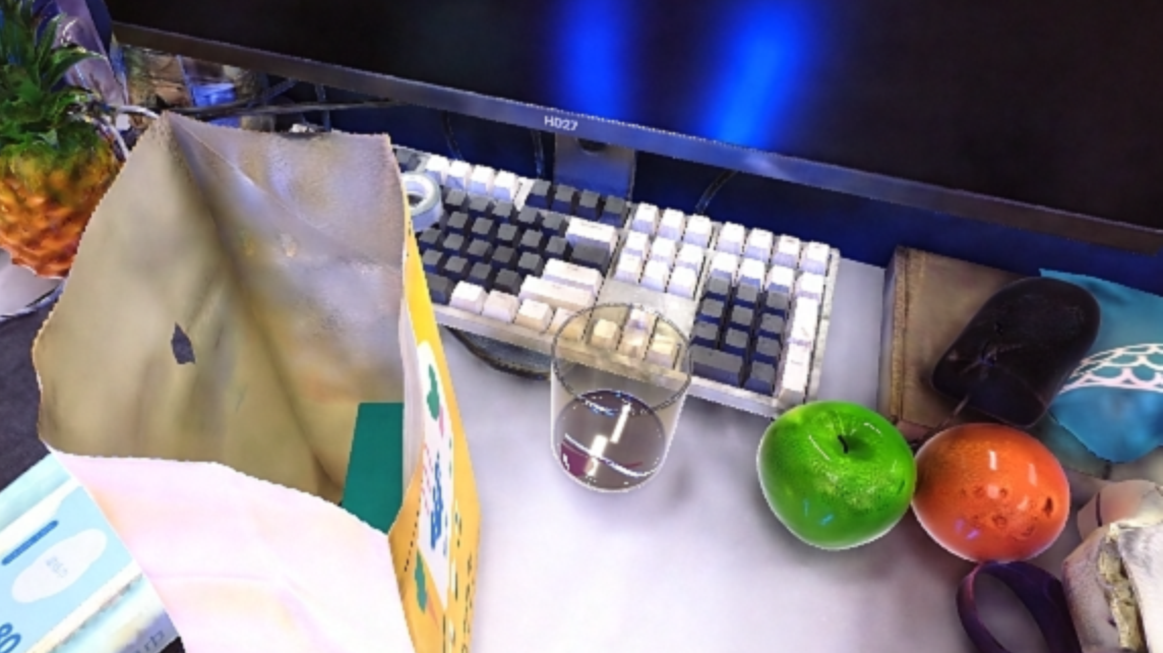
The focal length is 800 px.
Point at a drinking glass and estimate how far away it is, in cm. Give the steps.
Pixel: (615, 395)
Edges: (622, 303), (622, 492)
Size in pixels = 492 - 303 = 189 px
True size: about 11.3 cm
Depth = focal length * true size / size in pixels = 800 * 11.3 / 189 = 47.8 cm
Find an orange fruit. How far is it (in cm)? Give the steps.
Pixel: (964, 487)
Edges: (990, 423), (990, 558)
Size in pixels = 558 - 423 = 135 px
True size: about 7.0 cm
Depth = focal length * true size / size in pixels = 800 * 7.0 / 135 = 41.5 cm
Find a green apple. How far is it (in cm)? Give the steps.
Pixel: (846, 452)
Edges: (764, 496), (910, 448)
Size in pixels = sqrt((910 - 764)^2 + (496 - 448)^2) = 154 px
True size: about 8.1 cm
Depth = focal length * true size / size in pixels = 800 * 8.1 / 154 = 42.1 cm
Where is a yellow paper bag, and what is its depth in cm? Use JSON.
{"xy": [263, 576], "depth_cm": 23.3}
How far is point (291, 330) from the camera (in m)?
0.366
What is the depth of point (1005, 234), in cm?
56.3
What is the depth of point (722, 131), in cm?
42.7
